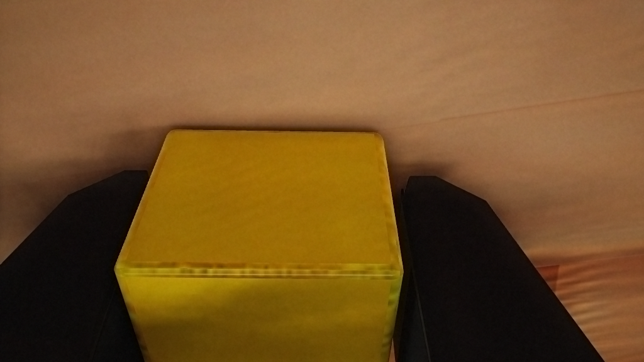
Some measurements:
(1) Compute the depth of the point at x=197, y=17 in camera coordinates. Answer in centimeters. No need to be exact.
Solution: 7 centimeters
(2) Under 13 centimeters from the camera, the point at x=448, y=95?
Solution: yes
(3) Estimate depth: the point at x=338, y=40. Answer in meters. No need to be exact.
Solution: 0.07 meters
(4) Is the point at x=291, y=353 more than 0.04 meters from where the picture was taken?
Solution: yes
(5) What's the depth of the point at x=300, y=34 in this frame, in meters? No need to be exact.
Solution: 0.07 meters
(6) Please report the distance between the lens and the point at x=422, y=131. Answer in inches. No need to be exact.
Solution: 3 inches
